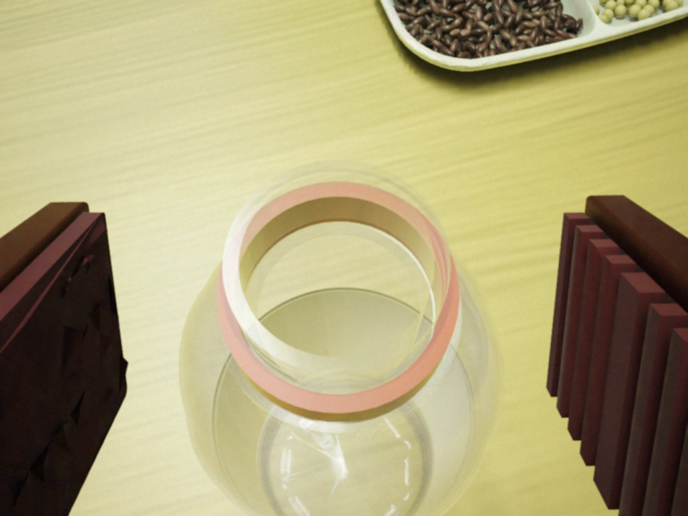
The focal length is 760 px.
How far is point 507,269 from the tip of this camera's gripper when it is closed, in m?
0.253

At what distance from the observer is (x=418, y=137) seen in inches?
13.67

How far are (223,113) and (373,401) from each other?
11.06 inches

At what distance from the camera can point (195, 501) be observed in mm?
289

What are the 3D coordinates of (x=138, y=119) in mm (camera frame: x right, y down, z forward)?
(-95, -64, 350)

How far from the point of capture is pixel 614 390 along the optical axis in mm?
62

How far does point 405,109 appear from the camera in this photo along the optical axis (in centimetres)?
35.3

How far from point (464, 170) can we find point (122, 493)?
0.644 ft

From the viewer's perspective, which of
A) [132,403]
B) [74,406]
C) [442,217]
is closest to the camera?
[74,406]

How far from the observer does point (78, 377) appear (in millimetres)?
67

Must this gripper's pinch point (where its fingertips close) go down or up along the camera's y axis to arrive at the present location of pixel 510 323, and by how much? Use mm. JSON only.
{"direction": "down", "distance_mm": 23}

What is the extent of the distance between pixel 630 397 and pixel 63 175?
320 mm

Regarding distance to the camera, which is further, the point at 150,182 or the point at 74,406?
the point at 150,182

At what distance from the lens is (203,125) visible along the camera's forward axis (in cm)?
34.9

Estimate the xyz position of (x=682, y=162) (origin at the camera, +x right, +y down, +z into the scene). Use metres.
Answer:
(0.153, -0.043, 0.343)

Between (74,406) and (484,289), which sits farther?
(484,289)

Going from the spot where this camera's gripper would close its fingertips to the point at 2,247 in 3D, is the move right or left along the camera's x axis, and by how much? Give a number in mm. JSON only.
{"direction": "left", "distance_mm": 28}

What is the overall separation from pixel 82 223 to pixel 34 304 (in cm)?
1.6

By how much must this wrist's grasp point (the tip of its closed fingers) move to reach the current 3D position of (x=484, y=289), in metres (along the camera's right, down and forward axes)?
(0.060, 0.009, 0.240)

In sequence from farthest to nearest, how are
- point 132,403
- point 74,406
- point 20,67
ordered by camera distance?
point 20,67 > point 132,403 > point 74,406

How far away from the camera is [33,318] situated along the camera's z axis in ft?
0.184

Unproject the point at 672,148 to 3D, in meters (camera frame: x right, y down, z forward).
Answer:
(0.150, -0.050, 0.345)

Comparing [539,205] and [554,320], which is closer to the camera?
[554,320]

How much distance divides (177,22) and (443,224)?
0.541 ft

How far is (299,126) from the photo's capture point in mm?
349

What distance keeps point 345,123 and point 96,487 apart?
0.615 ft

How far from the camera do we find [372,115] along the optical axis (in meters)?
0.351
